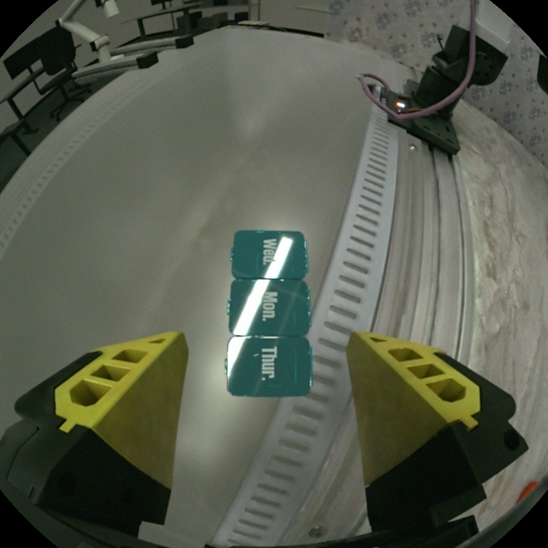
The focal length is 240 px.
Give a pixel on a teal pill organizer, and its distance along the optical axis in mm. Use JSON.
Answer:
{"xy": [269, 368], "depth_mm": 104}

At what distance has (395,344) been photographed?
7.6cm

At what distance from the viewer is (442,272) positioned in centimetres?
15.8

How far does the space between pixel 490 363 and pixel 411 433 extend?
167mm

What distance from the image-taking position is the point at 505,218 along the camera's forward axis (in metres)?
0.19

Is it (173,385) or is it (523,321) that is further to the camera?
(523,321)

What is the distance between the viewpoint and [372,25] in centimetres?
31.0

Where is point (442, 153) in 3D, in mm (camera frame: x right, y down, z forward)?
(209, -150, 220)

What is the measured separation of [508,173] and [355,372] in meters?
0.43

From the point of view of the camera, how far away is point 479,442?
27mm

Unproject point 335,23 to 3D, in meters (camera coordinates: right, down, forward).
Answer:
(0.148, -0.605, 0.339)

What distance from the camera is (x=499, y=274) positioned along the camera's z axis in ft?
0.52

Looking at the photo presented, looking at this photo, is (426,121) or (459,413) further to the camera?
(426,121)

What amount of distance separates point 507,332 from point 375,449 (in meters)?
0.19

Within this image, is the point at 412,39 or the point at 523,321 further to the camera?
the point at 412,39

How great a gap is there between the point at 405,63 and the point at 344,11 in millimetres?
198

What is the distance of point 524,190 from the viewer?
224 mm

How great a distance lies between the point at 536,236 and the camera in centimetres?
18.7
